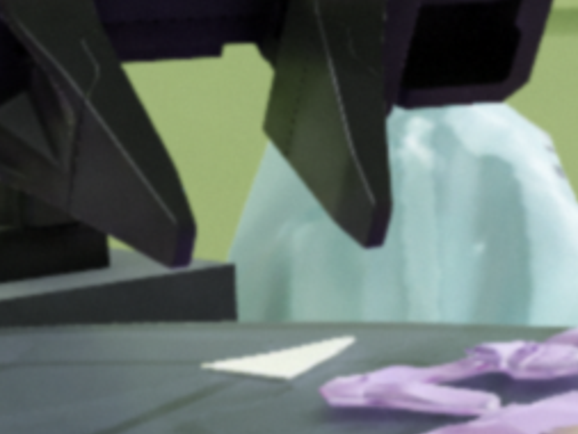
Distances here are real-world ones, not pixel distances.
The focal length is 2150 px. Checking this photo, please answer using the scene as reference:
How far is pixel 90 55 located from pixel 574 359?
0.282m

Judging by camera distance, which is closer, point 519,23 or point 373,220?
point 373,220

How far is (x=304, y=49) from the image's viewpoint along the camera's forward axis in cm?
44.7

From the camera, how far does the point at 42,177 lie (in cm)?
43.1

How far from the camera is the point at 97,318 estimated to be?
0.913 metres

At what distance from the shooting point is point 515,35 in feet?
1.632

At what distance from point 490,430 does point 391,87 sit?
12.4cm

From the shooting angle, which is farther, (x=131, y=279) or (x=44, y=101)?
(x=131, y=279)

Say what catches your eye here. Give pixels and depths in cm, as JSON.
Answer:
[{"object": "cream triangle", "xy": [300, 357], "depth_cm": 70.8}, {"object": "twisted purple scrap", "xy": [400, 382], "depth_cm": 64.5}]

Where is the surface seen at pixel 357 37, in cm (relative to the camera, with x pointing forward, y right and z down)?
(43.7, 1.4, -3.6)

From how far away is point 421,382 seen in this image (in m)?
0.649

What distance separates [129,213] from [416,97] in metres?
0.111

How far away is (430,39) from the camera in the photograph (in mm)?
510

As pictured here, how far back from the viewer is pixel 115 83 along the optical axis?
41.3 cm

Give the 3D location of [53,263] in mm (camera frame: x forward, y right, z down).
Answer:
(943, -102, 20)

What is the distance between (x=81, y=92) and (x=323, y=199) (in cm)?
5.6

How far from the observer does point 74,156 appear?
418 mm
